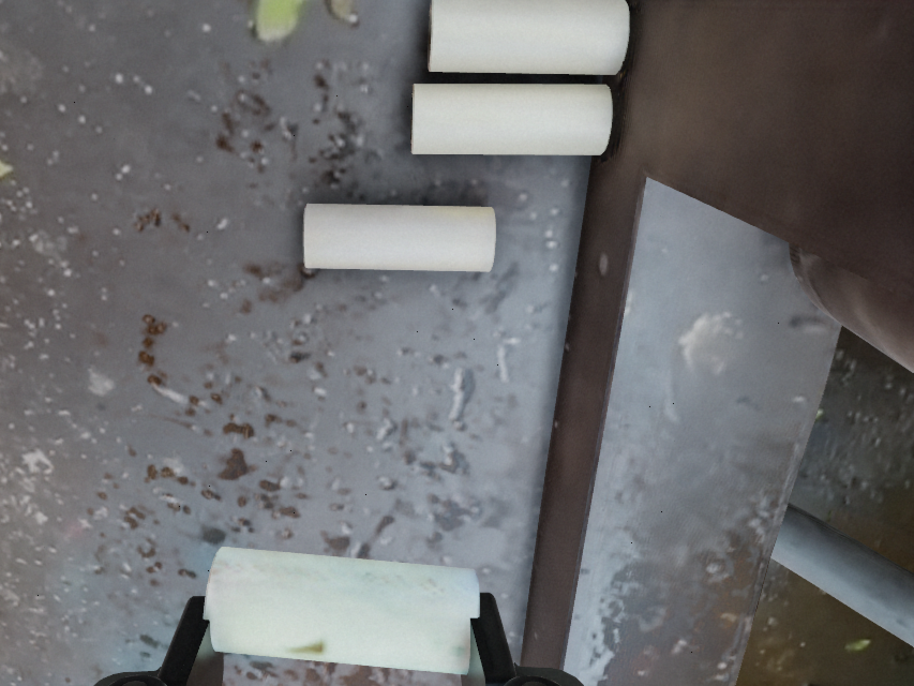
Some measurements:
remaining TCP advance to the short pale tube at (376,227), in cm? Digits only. 9.9
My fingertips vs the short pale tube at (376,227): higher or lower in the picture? lower
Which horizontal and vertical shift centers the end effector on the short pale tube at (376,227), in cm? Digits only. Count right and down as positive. (+0.9, -8.8)
